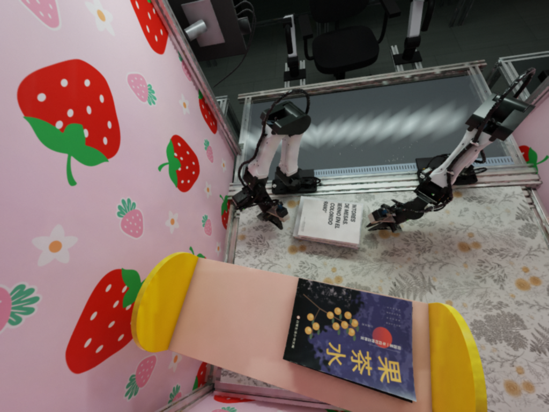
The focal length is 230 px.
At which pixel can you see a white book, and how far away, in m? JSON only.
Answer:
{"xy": [324, 219], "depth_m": 0.885}

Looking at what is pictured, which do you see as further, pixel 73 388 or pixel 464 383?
pixel 73 388

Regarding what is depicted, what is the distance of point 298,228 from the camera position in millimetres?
888

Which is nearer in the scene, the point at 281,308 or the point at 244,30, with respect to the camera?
the point at 281,308

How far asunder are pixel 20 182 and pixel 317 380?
0.559 meters

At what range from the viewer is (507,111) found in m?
0.562

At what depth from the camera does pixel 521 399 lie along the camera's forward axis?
2.093 ft

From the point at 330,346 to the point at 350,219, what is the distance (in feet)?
1.752

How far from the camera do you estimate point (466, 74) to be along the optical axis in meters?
1.213

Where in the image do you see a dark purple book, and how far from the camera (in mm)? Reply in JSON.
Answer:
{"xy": [379, 331], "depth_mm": 402}

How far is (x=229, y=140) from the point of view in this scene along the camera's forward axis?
109.4 centimetres

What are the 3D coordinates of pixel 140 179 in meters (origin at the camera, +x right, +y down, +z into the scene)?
(-0.315, -0.061, 0.545)

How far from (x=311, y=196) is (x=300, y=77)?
77.2cm

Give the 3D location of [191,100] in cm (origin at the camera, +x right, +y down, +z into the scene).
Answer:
(-28.6, -36.3, 80.3)

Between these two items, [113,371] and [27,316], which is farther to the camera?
[113,371]

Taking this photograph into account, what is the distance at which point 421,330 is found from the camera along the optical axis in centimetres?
41.4

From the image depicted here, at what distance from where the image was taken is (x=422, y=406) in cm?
37.3

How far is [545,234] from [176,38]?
136.9 centimetres

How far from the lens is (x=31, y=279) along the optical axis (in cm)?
33.7
